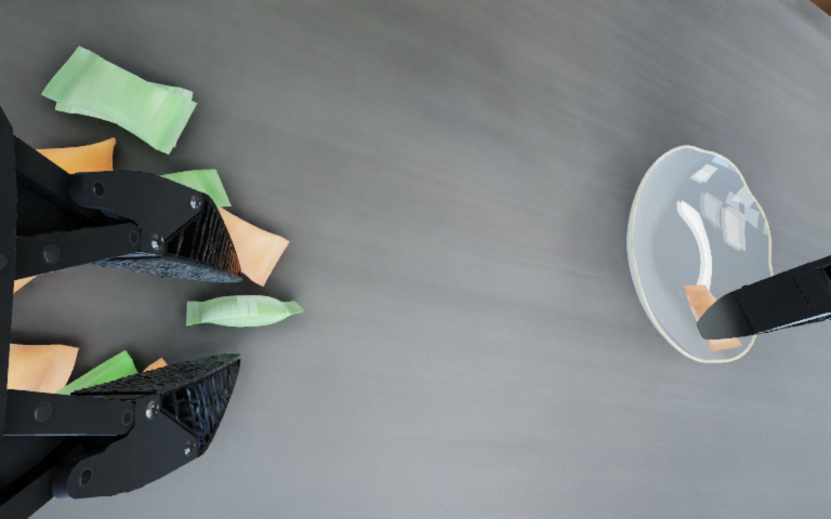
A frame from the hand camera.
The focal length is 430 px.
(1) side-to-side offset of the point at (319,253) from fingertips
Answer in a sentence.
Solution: Measured sideways from the fingers, the position of the point at (319,253) is 1.3 inches right.
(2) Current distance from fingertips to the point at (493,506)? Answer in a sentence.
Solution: Right now, the point at (493,506) is 7.1 inches from the gripper tips.
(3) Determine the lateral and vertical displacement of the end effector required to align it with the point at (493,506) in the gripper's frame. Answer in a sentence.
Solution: Aligning the claw with the point at (493,506) in the gripper's own frame takes 4.8 inches right and 4.3 inches down.
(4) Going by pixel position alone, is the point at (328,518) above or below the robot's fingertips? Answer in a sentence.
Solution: In the camera image, the point at (328,518) is below the robot's fingertips.
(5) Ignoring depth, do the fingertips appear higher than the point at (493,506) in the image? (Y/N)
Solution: Y.
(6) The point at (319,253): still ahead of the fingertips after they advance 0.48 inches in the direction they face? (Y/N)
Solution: Y
